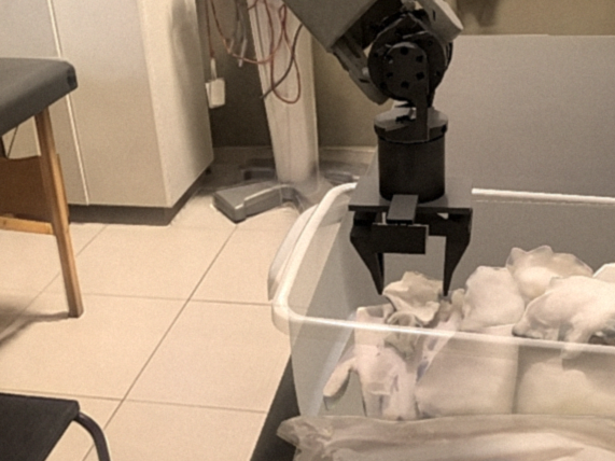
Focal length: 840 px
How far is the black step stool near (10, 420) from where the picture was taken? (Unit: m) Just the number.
1.70

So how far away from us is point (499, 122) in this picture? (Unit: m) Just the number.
1.44

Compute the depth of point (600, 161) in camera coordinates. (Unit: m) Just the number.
1.27

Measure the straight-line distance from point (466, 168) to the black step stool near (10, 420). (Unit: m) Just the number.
1.06

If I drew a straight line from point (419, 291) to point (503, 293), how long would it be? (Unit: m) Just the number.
0.09

